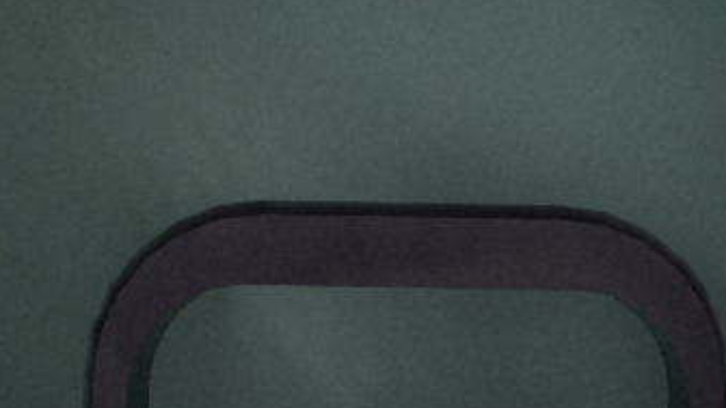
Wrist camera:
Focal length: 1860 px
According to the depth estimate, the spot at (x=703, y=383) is eleven centimetres from the camera.
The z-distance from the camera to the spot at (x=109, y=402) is eleven centimetres.
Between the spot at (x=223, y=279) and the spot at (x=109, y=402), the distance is one centimetre.
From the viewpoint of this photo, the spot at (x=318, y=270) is eleven centimetres away.
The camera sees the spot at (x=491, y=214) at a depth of eleven centimetres.
